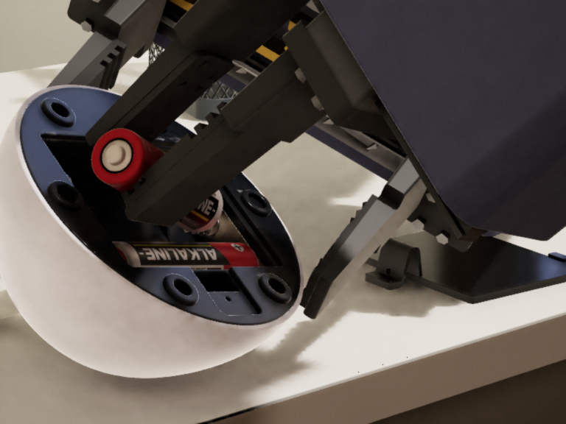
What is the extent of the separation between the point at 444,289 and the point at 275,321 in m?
0.10

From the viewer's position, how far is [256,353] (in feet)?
1.83

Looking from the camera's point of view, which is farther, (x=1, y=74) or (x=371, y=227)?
(x=1, y=74)

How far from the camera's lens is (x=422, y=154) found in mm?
436

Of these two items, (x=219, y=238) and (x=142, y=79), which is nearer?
(x=142, y=79)

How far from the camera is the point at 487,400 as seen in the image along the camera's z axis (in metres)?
0.61

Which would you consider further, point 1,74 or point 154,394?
point 1,74

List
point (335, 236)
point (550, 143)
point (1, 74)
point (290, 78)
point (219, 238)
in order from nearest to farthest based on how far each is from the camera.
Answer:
1. point (550, 143)
2. point (290, 78)
3. point (219, 238)
4. point (335, 236)
5. point (1, 74)

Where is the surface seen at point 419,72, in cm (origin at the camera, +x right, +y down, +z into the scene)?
(2.9, -2.9, 43.8)

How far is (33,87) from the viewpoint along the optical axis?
2.867 feet

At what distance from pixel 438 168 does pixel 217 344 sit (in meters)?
0.10

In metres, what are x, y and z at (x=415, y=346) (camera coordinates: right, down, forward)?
(0.036, 0.037, 0.564)

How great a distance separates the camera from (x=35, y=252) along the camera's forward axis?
19.62 inches

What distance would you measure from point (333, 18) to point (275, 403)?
11.7cm

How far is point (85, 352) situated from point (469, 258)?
16.4 cm

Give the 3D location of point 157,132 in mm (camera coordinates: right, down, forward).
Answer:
(-31, -20, 512)

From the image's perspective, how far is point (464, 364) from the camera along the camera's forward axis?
1.873 feet

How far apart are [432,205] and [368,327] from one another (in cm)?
4.1

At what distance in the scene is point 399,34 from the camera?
44.2 centimetres

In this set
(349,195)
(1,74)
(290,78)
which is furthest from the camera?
(1,74)

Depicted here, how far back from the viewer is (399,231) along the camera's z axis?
672 mm

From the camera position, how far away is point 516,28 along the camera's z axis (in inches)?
16.77

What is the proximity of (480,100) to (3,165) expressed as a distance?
0.14 m
